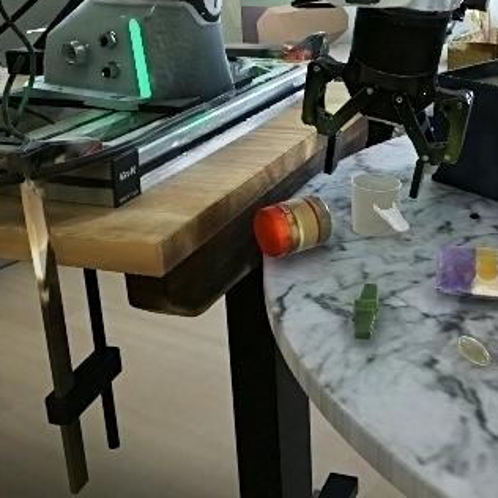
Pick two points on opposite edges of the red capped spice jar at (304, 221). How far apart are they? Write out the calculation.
Actual size ≈ 4.3 cm
Edge pixels: (297, 198), (312, 247)
Size in the image = √((312 − 297)² + (247 − 198)²) = 51 px
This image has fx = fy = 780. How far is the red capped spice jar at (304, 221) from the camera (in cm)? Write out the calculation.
Depth = focal length × actual size / size in the image = 780 × 4.3 / 51 = 65.8 cm
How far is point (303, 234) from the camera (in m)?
0.653
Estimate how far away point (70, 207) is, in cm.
63.5
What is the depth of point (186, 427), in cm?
168.1
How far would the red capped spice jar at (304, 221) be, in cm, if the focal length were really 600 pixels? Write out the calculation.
Depth = focal length × actual size / size in the image = 600 × 4.3 / 51 = 50.6 cm
